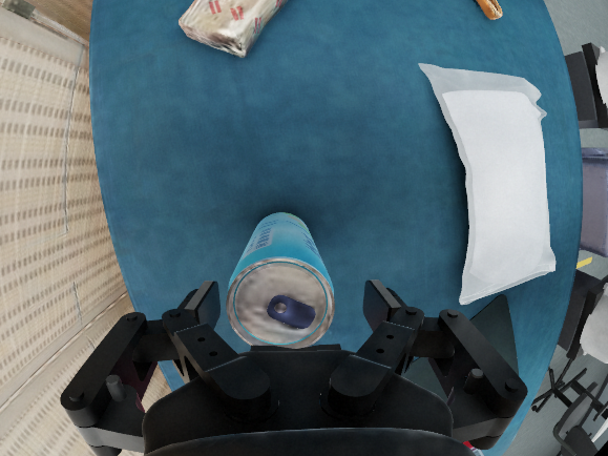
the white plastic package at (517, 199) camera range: 221 mm.
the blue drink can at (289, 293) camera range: 128 mm.
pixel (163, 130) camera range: 239 mm.
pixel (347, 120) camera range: 251 mm.
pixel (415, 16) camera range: 231 mm.
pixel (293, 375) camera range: 71 mm.
